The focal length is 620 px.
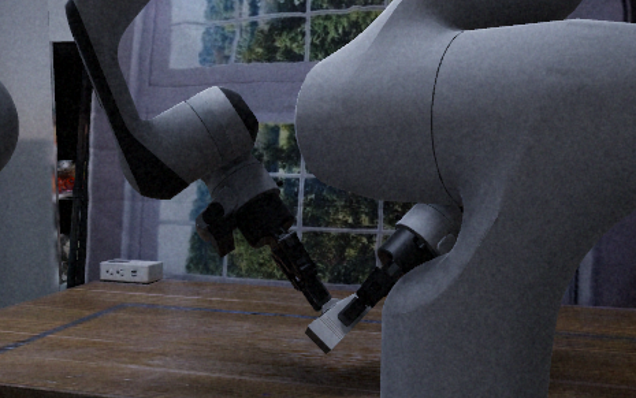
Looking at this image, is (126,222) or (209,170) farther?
(126,222)

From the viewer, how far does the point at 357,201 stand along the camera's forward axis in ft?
4.918

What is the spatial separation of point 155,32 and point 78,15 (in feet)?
3.281

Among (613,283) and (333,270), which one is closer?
(613,283)

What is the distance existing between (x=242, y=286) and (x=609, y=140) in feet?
4.286

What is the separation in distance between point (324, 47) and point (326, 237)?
0.463 meters

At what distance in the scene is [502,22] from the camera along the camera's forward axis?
425 millimetres

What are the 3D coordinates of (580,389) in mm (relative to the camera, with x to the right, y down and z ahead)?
(370, 267, 847)

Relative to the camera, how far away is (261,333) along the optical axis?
113.4 cm

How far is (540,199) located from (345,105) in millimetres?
134

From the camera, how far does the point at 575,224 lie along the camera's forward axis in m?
0.328

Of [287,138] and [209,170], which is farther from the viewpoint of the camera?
[287,138]

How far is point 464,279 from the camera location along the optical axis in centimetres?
34.6

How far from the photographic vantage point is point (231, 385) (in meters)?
0.874

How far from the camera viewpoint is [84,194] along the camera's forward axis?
1.779 m

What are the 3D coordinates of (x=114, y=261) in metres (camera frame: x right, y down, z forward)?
(-0.516, 0.161, 1.607)

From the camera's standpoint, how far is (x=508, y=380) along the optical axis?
0.353 metres
